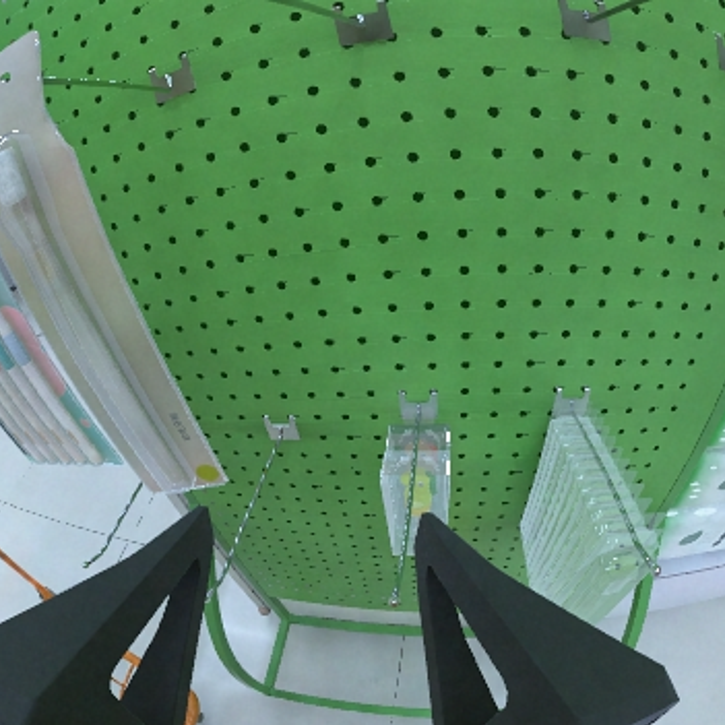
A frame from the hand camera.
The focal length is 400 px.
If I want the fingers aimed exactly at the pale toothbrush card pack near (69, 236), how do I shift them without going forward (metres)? left: 0.100 and up: 0.080
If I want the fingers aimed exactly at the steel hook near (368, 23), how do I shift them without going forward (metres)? right: 0.026 and up: 0.194
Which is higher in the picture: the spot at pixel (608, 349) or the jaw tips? the spot at pixel (608, 349)
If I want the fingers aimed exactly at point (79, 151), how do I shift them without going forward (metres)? left: 0.184 and up: 0.146
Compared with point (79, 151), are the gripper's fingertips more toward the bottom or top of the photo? bottom
